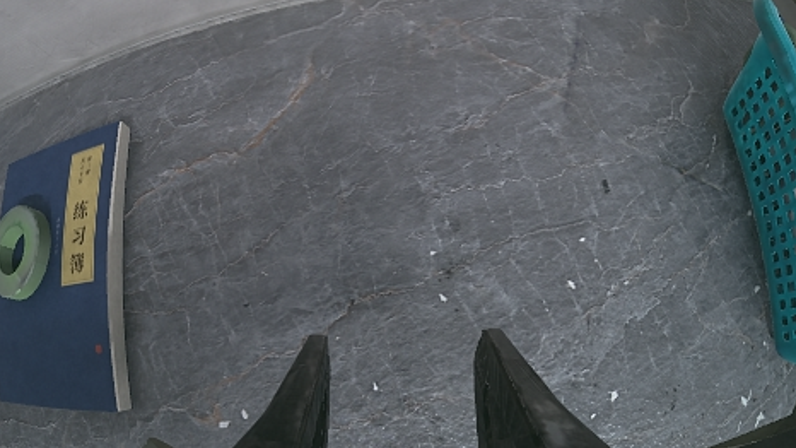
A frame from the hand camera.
> tool tip to the spot at pixel column 340, row 123, distance please
Report lengths in centimetres.
around 16.9 cm
> tool tip to the green ring, distance please
Report lengths in centimetres.
around 24.9 cm
> tool tip to the dark blue book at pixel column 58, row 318, distance please
Report lengths in centimetres.
around 23.1 cm
> tool tip to the teal plastic basket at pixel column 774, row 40, distance please
Report lengths in centimetres.
around 25.1 cm
> tool tip to the spot at pixel column 362, row 351, distance please
Report lengths in centimetres.
around 10.9 cm
